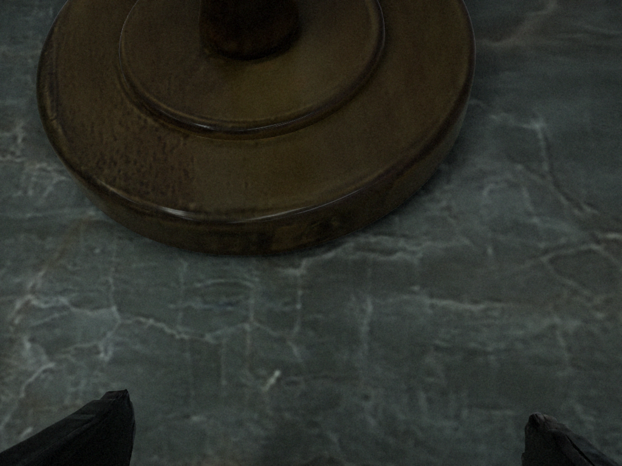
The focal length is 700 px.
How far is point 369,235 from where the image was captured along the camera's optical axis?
23.1cm

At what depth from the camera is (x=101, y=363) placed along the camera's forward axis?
21.4cm

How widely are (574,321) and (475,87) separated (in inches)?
3.83

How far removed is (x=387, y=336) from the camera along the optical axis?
0.696 ft

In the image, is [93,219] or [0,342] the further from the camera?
[93,219]

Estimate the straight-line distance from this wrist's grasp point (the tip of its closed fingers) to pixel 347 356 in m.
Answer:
0.070

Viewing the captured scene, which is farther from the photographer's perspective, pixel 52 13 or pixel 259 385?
pixel 52 13

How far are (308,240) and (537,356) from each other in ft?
0.254

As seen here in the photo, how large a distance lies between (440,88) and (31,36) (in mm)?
174

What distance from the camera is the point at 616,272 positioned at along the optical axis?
218 millimetres

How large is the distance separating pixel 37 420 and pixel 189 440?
4.6 centimetres

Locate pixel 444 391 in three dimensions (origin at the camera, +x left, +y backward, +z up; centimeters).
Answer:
(-3.9, -20.2, -4.6)

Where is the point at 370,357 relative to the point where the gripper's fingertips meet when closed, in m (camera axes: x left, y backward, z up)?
(-0.015, -0.069, -0.004)

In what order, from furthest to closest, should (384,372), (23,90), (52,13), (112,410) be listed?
(52,13)
(23,90)
(384,372)
(112,410)

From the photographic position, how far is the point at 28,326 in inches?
8.74

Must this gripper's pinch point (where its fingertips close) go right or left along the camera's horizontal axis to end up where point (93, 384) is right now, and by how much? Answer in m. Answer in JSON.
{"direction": "left", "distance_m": 0.068}

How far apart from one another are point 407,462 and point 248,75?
133 mm

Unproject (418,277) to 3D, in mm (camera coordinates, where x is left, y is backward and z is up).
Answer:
(-34, -222, -14)

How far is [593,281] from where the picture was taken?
0.217 m

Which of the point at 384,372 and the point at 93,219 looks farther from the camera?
the point at 93,219

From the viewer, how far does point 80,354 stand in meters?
0.216

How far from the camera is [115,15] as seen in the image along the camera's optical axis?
10.36 inches

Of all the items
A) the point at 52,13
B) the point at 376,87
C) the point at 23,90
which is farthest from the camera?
the point at 52,13

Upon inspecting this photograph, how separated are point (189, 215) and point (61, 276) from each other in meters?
0.052

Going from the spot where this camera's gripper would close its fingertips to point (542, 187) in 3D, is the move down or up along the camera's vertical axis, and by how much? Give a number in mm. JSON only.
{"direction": "up", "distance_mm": 49}

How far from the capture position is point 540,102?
256 millimetres

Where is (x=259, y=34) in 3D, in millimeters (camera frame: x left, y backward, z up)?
(17, -231, 65)
